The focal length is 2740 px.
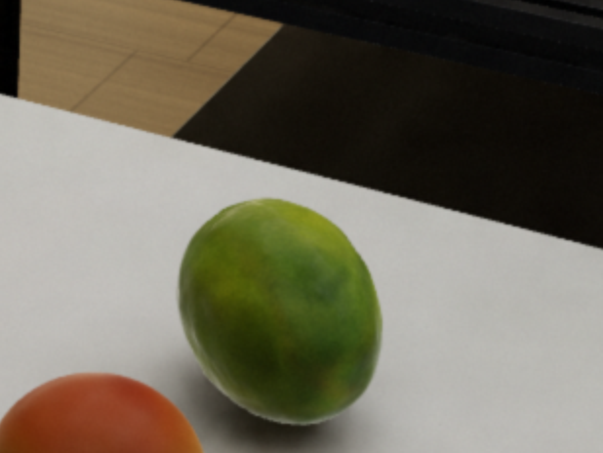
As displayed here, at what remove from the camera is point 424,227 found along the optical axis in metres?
1.02

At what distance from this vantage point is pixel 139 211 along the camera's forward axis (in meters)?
1.01

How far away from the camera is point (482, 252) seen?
100.6 cm

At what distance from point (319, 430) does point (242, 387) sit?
3.8cm

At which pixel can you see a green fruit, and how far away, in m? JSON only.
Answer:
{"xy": [281, 264], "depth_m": 0.858}

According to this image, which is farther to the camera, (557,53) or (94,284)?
(557,53)

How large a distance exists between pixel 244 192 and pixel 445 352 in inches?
5.09

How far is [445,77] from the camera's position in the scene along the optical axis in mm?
1661

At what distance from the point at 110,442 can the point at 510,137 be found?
0.84 metres

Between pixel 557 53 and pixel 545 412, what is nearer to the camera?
pixel 545 412

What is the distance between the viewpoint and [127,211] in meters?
1.01

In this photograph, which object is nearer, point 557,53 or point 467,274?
point 467,274

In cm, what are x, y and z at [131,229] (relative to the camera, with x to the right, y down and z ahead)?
(-6.2, 0.1, 100.0)

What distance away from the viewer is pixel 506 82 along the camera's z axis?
166.0 cm

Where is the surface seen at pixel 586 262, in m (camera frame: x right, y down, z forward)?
(0.104, 0.013, 1.005)

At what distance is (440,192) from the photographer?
1527 millimetres

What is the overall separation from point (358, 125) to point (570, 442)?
2.330 ft

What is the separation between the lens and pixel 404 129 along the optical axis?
5.225 ft
